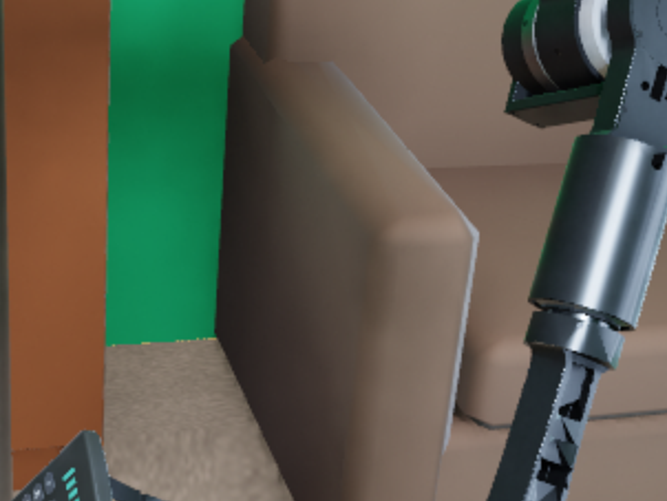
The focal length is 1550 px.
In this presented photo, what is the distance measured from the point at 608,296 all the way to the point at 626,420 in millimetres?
1474

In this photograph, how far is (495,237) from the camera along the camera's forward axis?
2.46 metres

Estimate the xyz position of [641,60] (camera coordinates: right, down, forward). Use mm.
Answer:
(184, -113, 931)

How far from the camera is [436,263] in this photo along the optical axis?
205.0 cm

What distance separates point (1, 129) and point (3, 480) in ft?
0.75

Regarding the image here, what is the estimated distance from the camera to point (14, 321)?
232.4 cm

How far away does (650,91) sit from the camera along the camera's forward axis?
93.4cm

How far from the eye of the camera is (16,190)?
7.329 feet

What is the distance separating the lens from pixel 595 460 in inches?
91.12

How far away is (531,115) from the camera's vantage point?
3.448 ft

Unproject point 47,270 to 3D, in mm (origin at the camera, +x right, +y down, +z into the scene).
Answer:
(-424, 30, 2303)

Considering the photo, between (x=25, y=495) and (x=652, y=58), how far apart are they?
0.49 m

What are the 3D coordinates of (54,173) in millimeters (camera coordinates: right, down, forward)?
(-401, -110, 2239)

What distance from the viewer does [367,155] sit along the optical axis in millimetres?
2210

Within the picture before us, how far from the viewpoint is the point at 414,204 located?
207.1cm
